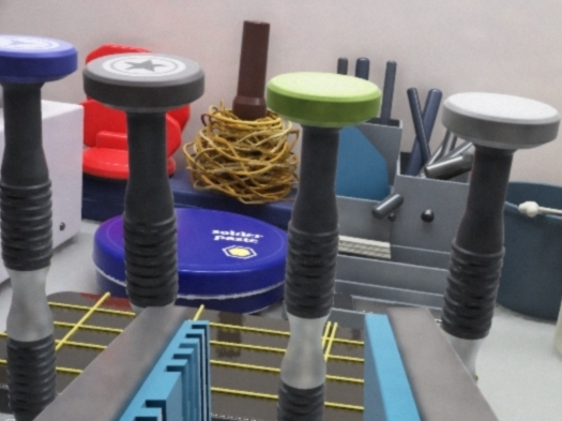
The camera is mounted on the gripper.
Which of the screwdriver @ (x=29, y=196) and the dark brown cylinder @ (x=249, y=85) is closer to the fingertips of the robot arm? I'd say the screwdriver.
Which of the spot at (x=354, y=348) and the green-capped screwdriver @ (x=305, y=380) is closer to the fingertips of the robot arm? I'd say the green-capped screwdriver @ (x=305, y=380).
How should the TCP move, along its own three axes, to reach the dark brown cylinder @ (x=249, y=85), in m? In the end effector's own frame, reaching the dark brown cylinder @ (x=249, y=85) takes a move of 0.035 m to the left, 0.053 m up and 0.321 m forward.
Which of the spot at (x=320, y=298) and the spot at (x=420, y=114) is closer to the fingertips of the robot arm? I'd say the spot at (x=320, y=298).
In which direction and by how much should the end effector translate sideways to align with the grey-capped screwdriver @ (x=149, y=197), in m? 0.025 m to the left or so.
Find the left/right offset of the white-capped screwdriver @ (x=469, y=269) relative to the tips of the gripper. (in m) Close to 0.031 m to the right.
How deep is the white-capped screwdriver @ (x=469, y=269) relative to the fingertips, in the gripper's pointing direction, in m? 0.030 m in the pointing direction.
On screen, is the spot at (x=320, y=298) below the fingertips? No.
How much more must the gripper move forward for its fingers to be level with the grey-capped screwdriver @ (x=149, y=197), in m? 0.028 m from the fingertips.
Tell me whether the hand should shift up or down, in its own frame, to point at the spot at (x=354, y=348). For pointing at the spot at (x=354, y=348), the required vertical shift in the tool frame is down.
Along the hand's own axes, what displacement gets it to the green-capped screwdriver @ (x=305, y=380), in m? It's 0.002 m to the right, 0.013 m down and 0.039 m forward.
